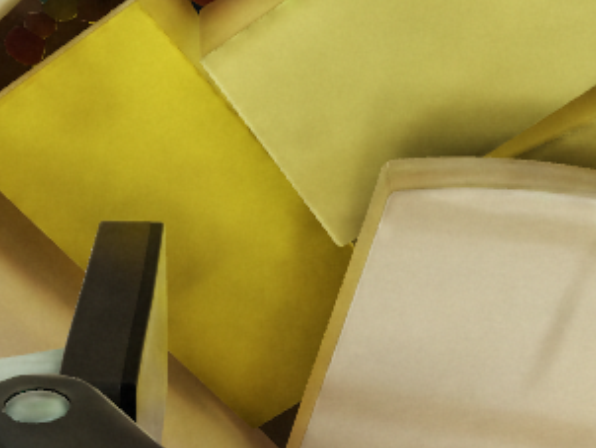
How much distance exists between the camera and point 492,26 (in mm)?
170

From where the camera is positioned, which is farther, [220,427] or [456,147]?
[220,427]

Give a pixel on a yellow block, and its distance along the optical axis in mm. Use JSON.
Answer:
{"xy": [389, 24], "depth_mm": 169}

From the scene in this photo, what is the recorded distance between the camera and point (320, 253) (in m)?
0.196

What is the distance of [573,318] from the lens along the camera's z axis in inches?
7.05

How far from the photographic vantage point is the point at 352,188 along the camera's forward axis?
176 mm

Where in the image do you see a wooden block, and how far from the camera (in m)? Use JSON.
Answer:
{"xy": [494, 372], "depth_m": 0.184}

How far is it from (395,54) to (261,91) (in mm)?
16

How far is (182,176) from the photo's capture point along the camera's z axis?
18.6cm

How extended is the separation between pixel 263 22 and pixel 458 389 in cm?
5.2

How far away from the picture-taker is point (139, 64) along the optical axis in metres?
0.175

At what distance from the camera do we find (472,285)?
0.574 ft

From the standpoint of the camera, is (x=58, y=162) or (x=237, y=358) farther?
(x=237, y=358)

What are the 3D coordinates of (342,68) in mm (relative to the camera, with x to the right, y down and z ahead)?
(5, -18, 171)

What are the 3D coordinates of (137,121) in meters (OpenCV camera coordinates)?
(-0.020, -0.013, 0.180)

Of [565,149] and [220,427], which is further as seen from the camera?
[220,427]

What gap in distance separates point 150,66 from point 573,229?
5.3 cm

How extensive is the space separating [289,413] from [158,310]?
0.235ft

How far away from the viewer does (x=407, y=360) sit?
0.182m
